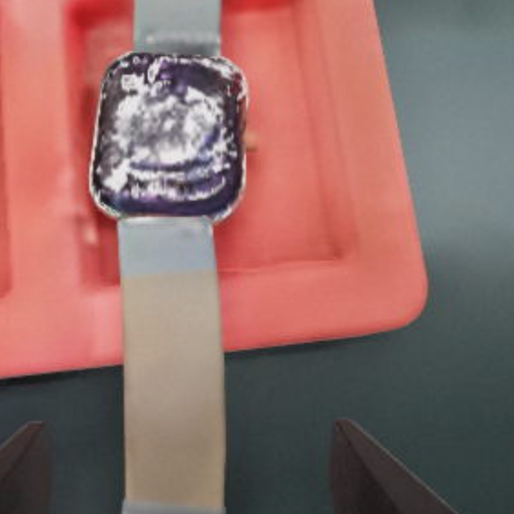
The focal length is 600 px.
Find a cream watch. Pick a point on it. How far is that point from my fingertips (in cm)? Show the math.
Where the fingertips would meet: at (190, 448), depth ≈ 10.6 cm
Cream watch: at (197, 143), depth ≈ 13.3 cm
Ahead = object depth - fingertip depth = 13.3 - 10.6 = 2.7 cm
Right of the fingertips ≈ 0.2 cm
Down from the fingertips ≈ -5.6 cm
Total distance = √(ahead² + right² + down²) = √(2.7² + 0.2² + (-5.6)²) = 6.2 cm
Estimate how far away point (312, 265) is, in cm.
13.1
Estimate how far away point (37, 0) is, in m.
0.14
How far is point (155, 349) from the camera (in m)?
0.12
